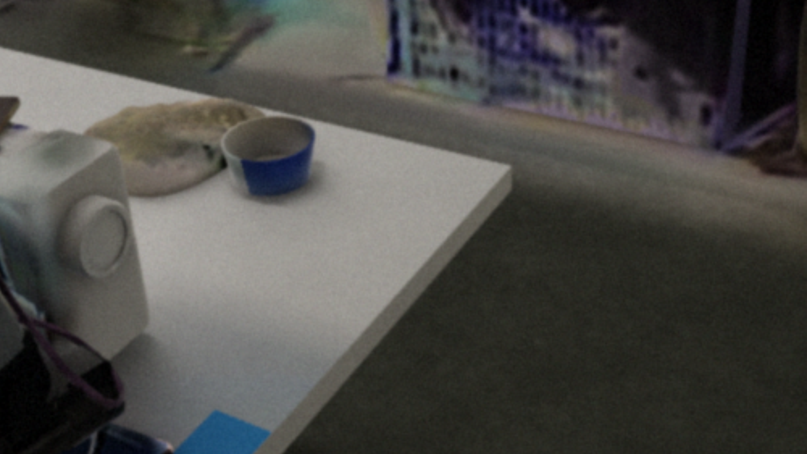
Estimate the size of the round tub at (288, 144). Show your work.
Real size ≈ 11.0 cm
Edge pixels: (224, 156), (312, 156)
Size in pixels = 312 − 224 = 88 px
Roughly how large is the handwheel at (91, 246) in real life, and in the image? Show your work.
Real size ≈ 7.5 cm
Edge pixels: (82, 276), (107, 198)
Size in pixels = √((107 − 82)² + (276 − 198)²) = 82 px
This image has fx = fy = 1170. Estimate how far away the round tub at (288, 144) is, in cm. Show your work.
Distance from the camera = focal length × real size / size in pixels = 1170 × 11.0 / 88 = 146.2 cm
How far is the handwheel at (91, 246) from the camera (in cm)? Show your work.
Distance from the camera = focal length × real size / size in pixels = 1170 × 7.5 / 82 = 107.0 cm
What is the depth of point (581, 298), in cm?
243.3
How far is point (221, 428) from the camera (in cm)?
110.6
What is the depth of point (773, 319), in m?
2.32
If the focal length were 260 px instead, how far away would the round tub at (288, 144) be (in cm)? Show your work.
Distance from the camera = focal length × real size / size in pixels = 260 × 11.0 / 88 = 32.5 cm
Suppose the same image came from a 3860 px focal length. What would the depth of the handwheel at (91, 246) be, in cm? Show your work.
Distance from the camera = focal length × real size / size in pixels = 3860 × 7.5 / 82 = 353.0 cm
